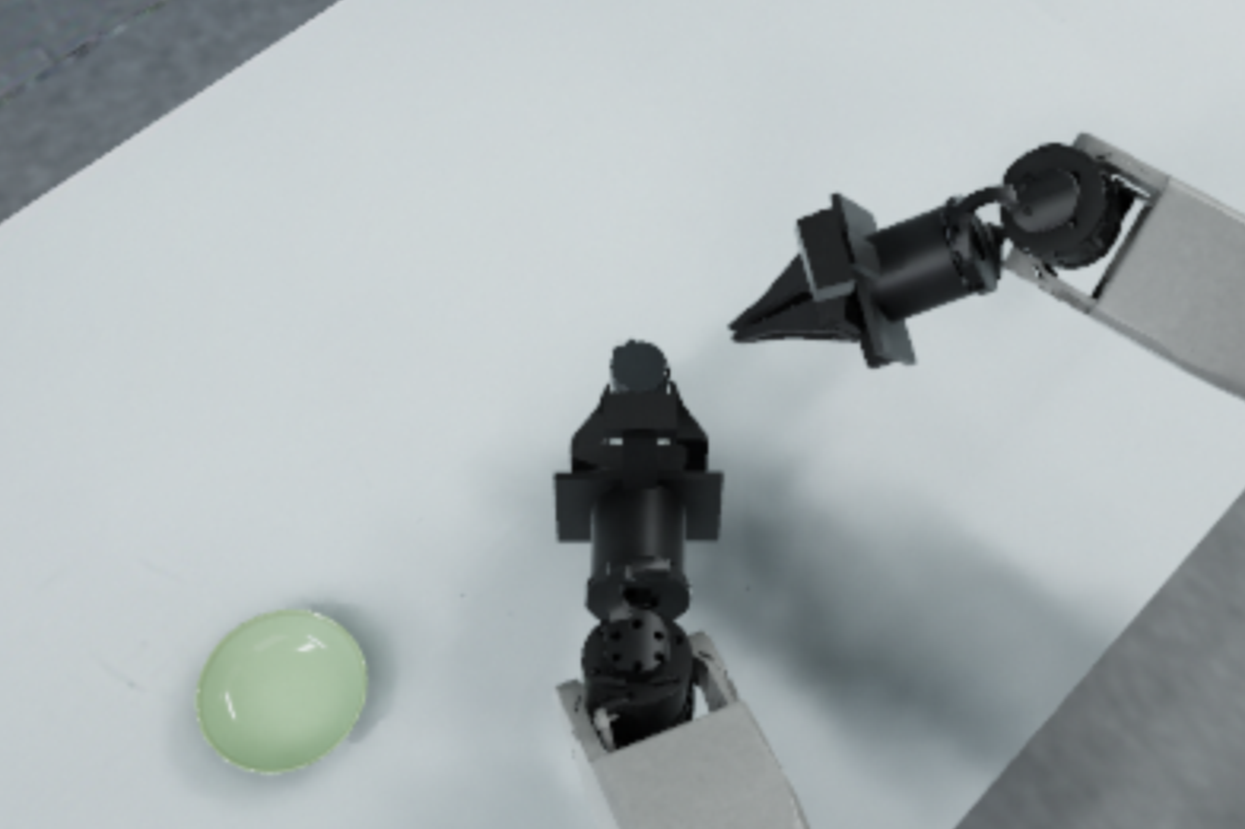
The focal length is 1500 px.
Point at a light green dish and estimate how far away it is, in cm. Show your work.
Pixel: (287, 659)
Edges: (225, 635), (336, 746)
Size in pixels = sqrt((336 - 225)**2 + (746 - 635)**2) = 157 px
Physical size ~ 9.9 cm
Distance from the camera = focal length * physical size / size in pixels = 1500 * 9.9 / 157 = 94.6 cm
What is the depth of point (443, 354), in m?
1.05
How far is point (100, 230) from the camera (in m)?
1.07
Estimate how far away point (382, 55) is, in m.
1.16
